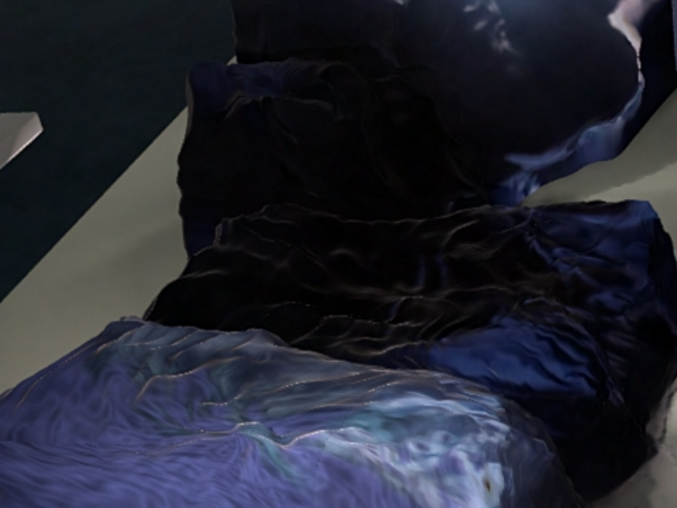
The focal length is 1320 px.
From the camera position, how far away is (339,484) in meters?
2.097

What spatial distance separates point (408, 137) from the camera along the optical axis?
3.446 metres

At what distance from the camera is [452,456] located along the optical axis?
211.4 cm

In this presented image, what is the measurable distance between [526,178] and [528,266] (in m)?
0.685

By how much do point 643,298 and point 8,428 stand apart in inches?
53.87

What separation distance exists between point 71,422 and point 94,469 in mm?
158

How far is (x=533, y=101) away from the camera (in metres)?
3.690

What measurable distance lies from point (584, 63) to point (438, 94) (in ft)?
1.387

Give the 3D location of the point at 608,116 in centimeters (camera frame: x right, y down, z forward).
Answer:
(75.8, -38.8, 367.6)

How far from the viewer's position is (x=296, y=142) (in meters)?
3.240

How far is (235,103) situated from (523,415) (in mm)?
1401

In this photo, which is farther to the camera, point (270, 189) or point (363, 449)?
point (270, 189)

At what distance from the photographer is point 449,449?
213.6 centimetres

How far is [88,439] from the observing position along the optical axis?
92.68 inches

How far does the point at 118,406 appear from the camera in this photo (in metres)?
2.414

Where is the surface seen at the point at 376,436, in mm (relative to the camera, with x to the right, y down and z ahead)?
(63, 304, 2187)

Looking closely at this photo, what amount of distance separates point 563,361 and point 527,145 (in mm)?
1078

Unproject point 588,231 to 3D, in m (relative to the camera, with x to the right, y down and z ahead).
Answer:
(0.592, -0.055, 3.081)

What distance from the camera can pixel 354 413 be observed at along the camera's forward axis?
224.9 cm
